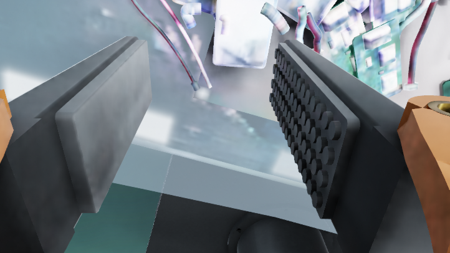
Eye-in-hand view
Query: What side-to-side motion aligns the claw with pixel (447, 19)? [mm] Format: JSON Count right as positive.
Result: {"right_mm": 93}
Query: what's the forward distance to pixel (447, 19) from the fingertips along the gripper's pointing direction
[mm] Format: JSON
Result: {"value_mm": 29}
